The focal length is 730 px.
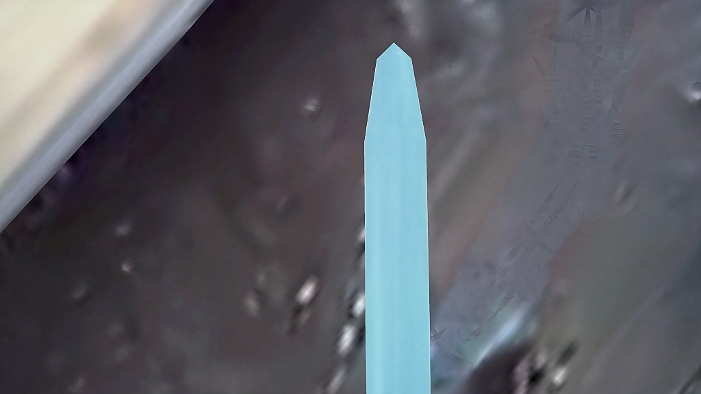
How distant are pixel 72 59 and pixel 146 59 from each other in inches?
0.74

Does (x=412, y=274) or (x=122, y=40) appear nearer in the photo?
(x=412, y=274)

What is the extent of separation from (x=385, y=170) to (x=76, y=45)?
0.409 ft

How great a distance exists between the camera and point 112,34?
0.615 ft

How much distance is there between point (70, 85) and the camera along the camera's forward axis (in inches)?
7.19

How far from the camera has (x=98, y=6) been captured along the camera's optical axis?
189mm

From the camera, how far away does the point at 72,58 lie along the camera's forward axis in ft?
0.60

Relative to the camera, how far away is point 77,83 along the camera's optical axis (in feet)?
0.60

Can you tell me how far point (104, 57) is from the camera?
0.19 meters

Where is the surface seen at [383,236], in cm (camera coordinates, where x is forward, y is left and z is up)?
(9.2, -0.4, -0.5)

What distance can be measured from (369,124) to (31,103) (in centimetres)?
11.9

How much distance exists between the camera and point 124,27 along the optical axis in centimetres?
18.8

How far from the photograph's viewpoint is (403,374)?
0.304 ft

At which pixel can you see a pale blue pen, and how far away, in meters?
[400,141], 0.091 meters

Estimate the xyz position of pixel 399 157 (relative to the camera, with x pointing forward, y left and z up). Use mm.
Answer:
(91, -6, 5)

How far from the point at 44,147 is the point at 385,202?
0.386 feet

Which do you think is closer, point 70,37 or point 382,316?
point 382,316
